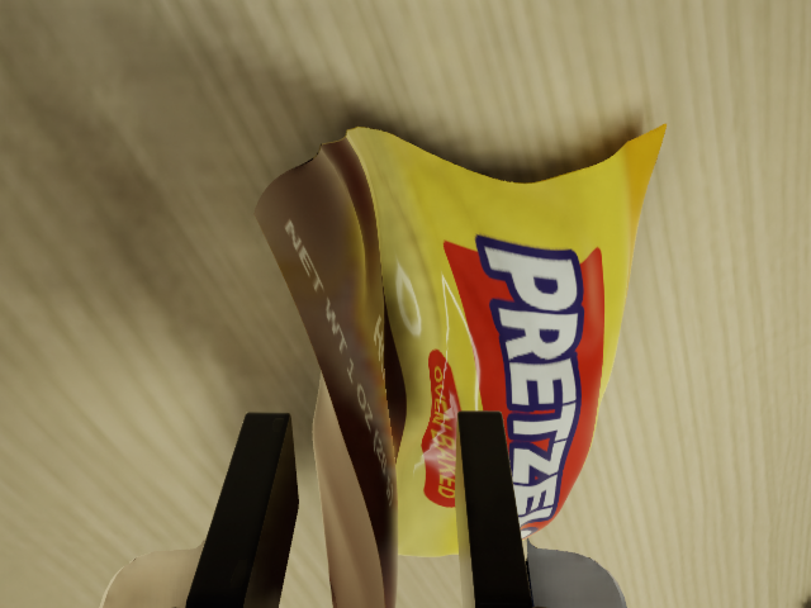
Could you say whether the spot at pixel [712, 98] or the yellow snack packet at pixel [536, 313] is closer to the end effector tips?
1: the yellow snack packet 2: the spot at pixel [712, 98]
1
Please estimate how far the spot at pixel [93, 394] lies ahead of the gripper tips along its pointing axis.
1: 1.2 cm 2: 2.2 cm
2
The spot at pixel [93, 394] is to the right of the end effector, true?
1: No 2: Yes
1
After a 3.9 cm push forward along its pointing axis, is the end effector still shy of the spot at pixel [113, 502]?
1: No 2: Yes
1
Which way is the spot at pixel [113, 502], left or right of the gripper jaws?
1: left 2: right
1
